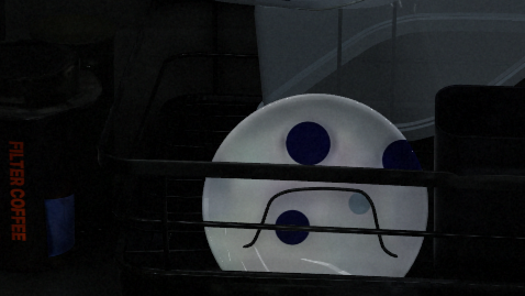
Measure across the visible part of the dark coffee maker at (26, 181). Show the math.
Physical size ≈ 15.2 cm
Edges: (26, 39), (26, 272)
Apparent size = 272 − 39 = 233 px
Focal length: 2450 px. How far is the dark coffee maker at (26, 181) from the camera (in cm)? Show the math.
Distance = focal length × physical size ÷ apparent size = 2450 × 15.2 ÷ 233 = 159.8 cm
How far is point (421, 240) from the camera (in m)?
1.50
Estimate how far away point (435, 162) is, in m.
1.45
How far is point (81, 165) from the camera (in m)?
1.65
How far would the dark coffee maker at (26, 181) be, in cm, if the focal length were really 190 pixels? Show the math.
Distance = focal length × physical size ÷ apparent size = 190 × 15.2 ÷ 233 = 12.4 cm
